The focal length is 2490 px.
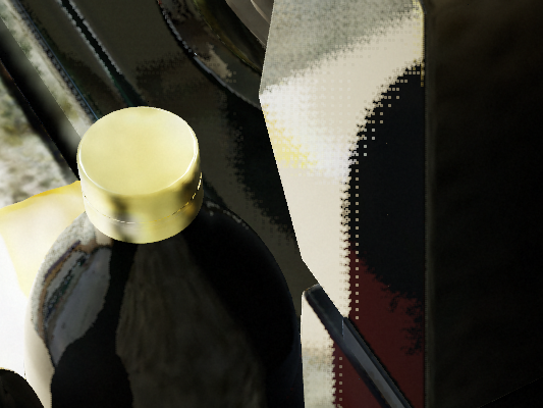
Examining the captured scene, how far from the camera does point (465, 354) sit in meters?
0.726

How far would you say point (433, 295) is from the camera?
69.6 centimetres

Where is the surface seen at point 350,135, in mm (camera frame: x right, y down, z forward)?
(22, -19, 697)

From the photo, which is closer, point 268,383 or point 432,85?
point 432,85

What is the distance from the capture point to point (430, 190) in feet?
2.166

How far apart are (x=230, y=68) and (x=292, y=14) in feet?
0.906

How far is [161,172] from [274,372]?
0.277 ft

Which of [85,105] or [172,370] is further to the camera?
[85,105]

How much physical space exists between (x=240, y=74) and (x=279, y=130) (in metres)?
0.219

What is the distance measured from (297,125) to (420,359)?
0.257ft

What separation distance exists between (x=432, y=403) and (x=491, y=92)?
0.129 meters

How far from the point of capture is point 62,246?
0.730m

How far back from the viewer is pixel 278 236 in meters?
0.928

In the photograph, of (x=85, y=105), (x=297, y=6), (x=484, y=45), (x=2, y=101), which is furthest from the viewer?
(x=2, y=101)

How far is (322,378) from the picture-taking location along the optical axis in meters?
0.814

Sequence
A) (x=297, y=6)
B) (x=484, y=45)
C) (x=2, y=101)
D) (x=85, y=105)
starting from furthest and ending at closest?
(x=2, y=101), (x=85, y=105), (x=297, y=6), (x=484, y=45)

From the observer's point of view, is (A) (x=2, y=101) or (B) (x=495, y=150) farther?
(A) (x=2, y=101)

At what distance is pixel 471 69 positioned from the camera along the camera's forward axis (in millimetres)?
631

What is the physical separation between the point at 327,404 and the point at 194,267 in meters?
0.129

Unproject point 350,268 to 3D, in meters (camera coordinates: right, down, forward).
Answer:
(0.024, 0.019, 0.749)

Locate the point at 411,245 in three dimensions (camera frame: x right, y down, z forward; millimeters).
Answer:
(39, 11, 689)

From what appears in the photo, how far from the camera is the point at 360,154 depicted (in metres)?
0.697

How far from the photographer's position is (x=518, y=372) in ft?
2.456
